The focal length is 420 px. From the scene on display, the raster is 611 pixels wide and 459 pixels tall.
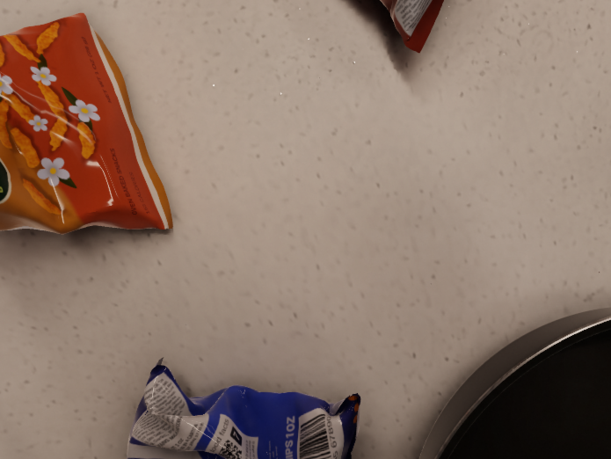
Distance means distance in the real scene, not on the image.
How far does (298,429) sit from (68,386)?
0.494ft

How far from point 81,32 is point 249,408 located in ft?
0.73

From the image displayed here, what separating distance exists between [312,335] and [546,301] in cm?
14.4

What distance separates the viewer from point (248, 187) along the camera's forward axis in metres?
0.26

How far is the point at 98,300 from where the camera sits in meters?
0.27

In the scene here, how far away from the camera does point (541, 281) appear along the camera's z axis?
23.5 cm

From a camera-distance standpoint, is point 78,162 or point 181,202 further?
point 181,202

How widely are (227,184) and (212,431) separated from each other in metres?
0.14

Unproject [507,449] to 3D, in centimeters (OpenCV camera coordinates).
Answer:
(12.4, 13.5, 23.2)

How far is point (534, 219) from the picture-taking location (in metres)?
0.24

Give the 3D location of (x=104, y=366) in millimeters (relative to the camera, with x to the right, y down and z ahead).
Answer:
(-121, 84, 266)

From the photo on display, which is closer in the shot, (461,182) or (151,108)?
(461,182)

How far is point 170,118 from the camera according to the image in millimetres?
263

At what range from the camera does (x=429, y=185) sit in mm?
244

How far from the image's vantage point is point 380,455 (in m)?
0.24

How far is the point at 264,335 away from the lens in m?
0.26

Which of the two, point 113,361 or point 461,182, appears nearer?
point 461,182
